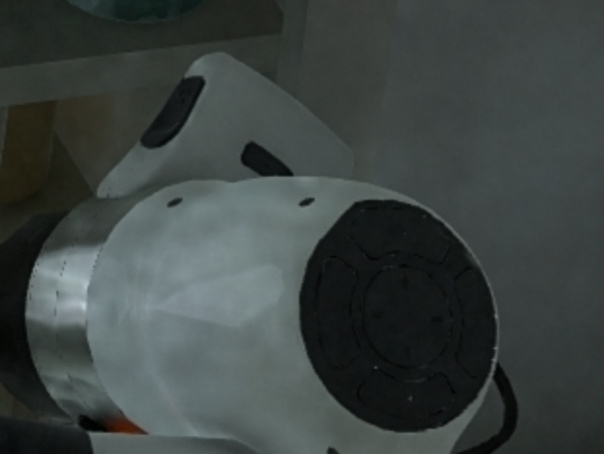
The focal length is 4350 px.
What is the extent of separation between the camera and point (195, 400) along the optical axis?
52.97 inches

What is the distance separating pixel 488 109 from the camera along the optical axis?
7.173 feet

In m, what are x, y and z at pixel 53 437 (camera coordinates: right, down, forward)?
(-0.075, 0.063, 1.308)

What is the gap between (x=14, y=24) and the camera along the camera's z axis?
5.613ft

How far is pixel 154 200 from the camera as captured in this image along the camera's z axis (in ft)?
4.586

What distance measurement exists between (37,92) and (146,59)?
45mm

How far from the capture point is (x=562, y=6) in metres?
2.165

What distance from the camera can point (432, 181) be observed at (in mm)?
2200

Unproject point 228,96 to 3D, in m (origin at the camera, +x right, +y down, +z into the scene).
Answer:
(-0.024, -0.043, 1.444)

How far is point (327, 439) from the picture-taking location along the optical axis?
1302 mm

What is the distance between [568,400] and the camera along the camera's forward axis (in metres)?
2.332

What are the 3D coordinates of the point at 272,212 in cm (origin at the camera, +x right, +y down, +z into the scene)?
(-0.9, -0.4, 131.9)

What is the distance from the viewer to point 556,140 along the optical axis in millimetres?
2217
